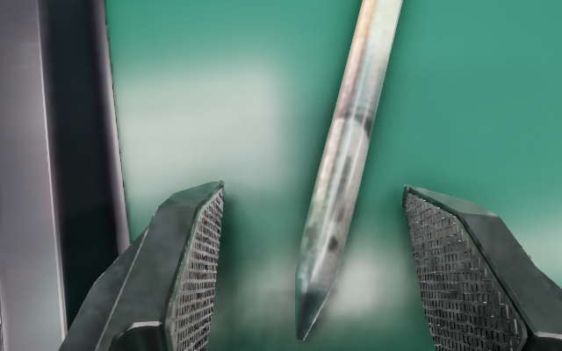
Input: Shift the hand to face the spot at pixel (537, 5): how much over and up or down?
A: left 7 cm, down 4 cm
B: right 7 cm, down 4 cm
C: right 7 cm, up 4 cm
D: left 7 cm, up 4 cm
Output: C: right 7 cm, up 4 cm
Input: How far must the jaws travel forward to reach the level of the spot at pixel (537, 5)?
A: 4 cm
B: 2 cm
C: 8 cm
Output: A: 4 cm
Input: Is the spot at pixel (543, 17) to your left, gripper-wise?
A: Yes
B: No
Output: B: No
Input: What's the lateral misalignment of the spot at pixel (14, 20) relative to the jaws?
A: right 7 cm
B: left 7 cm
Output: B: left 7 cm
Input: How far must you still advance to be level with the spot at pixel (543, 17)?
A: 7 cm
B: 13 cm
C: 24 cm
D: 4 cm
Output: D: 4 cm
